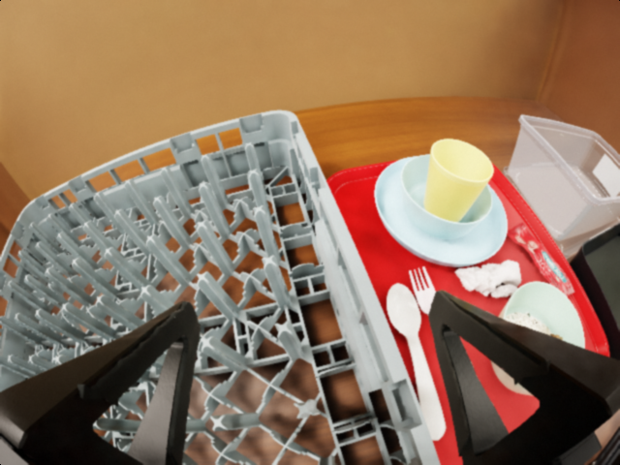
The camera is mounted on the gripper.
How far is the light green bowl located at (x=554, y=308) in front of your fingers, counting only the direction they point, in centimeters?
In the pointing direction, the distance still to close between the jaws and the light green bowl located at (x=554, y=308) is 6.2 centimeters.
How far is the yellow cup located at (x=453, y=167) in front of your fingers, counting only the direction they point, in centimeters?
In the pointing direction, the distance still to close between the jaws and the yellow cup located at (x=453, y=167) is 23.0 centimeters.
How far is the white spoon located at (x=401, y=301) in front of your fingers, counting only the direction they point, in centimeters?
In the pointing direction, the distance still to close between the jaws and the white spoon located at (x=401, y=301) is 12.1 centimeters.
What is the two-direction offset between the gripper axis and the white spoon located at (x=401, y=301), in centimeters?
In the gripper's own frame, pointing the fingers straight at the white spoon located at (x=401, y=301) calls for a shift of 9.4 centimeters to the right and 10.8 centimeters down.
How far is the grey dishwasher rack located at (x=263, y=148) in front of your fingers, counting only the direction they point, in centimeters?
In the pointing direction, the distance still to close between the jaws and the grey dishwasher rack located at (x=263, y=148) is 31.1 centimeters.
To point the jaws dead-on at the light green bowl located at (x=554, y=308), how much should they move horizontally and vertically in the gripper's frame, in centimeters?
In the end effector's frame, pointing the fingers straight at the light green bowl located at (x=554, y=308) calls for a shift of 26.9 centimeters to the right and 9.5 centimeters down.
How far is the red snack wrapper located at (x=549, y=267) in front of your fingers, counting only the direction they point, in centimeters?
In the pointing direction, the distance still to close between the jaws and the red snack wrapper located at (x=549, y=267) is 11.9 centimeters.
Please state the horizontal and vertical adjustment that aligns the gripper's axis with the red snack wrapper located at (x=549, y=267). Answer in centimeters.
To line the gripper up with the red snack wrapper located at (x=549, y=267) in its own frame, it should move 30.9 centimeters to the right and 8.2 centimeters down.
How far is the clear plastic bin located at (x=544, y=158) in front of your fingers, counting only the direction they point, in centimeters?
In the pointing direction, the distance still to close between the jaws and the clear plastic bin located at (x=544, y=158) is 20.0 centimeters.
